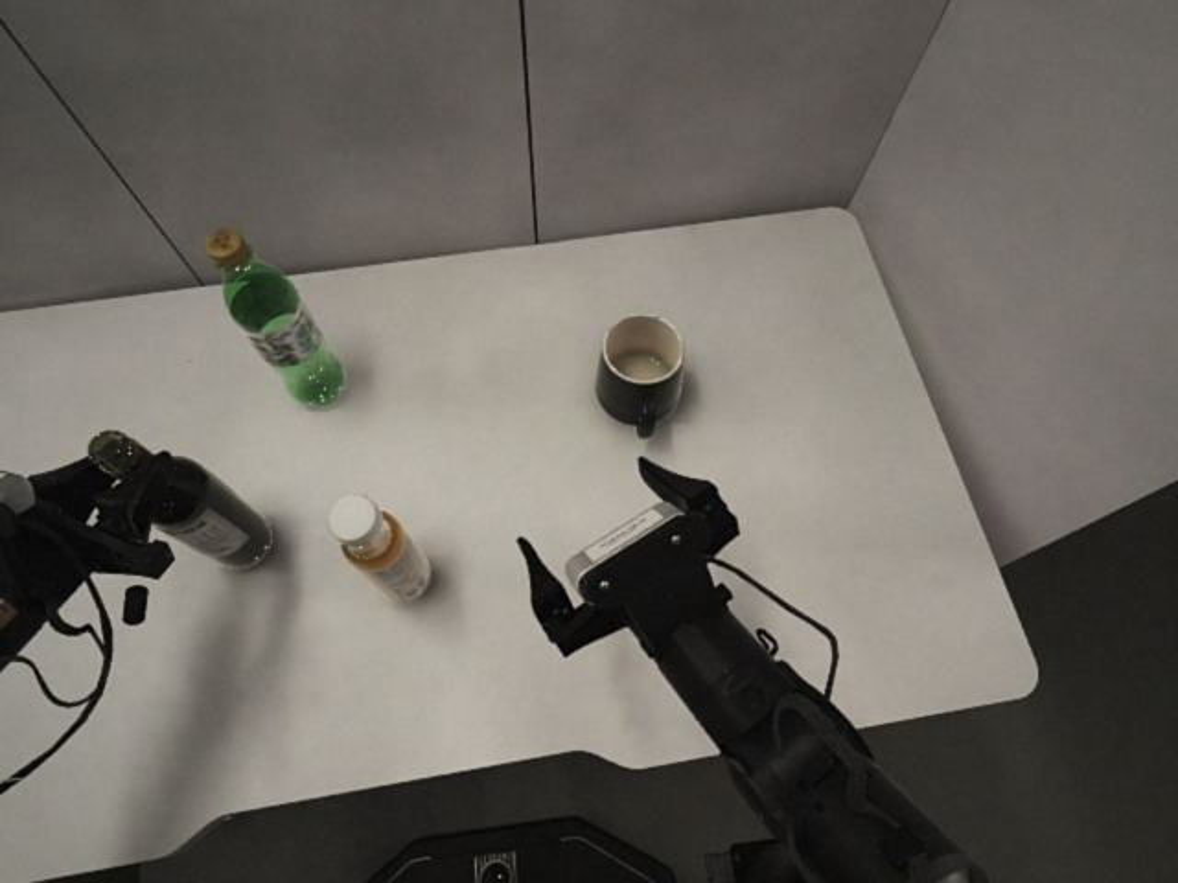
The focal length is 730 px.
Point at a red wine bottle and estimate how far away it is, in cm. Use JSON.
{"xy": [203, 504], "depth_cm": 60.4}
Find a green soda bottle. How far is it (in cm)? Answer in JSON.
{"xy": [304, 352], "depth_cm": 70.4}
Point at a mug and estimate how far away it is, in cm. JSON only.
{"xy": [652, 365], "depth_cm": 81.8}
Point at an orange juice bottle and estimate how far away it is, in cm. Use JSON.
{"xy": [407, 573], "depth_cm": 64.7}
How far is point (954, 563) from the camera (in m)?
0.739
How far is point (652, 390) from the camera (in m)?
0.724
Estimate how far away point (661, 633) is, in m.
0.424
